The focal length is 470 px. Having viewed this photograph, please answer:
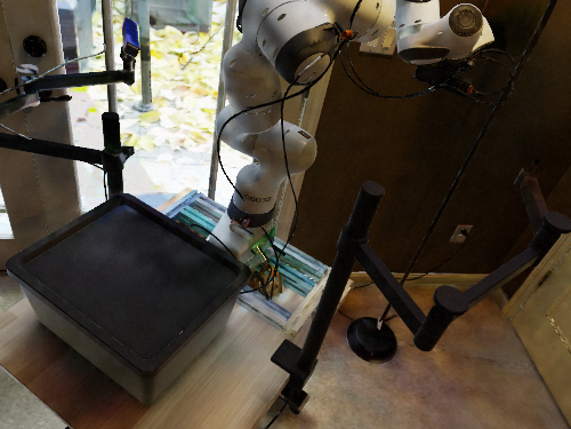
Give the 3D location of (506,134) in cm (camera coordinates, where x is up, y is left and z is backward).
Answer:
(30.9, -85.2, -185.3)

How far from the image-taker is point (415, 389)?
1965 millimetres

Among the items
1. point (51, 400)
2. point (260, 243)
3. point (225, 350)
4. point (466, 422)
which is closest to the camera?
point (51, 400)

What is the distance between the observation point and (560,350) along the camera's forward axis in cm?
203.2

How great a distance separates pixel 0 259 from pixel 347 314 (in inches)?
59.46

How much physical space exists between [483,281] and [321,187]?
1184mm

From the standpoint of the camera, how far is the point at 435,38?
1.018m

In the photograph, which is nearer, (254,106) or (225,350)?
(254,106)

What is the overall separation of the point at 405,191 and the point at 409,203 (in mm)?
72

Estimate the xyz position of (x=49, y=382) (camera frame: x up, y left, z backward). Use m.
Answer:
(-0.351, 0.493, -0.985)

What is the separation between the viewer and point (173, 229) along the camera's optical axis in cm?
111.8

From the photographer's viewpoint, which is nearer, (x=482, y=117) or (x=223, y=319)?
(x=223, y=319)

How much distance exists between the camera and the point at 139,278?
39.55 inches

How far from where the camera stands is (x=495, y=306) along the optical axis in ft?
7.874

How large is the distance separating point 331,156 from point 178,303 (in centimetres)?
100.7

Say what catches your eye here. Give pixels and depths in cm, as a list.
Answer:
- storage box lid (127, 275): 100.5 cm
- floor lamp (371, 340): 205.1 cm

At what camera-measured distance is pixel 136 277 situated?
39.57 inches

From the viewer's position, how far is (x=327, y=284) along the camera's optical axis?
924 millimetres
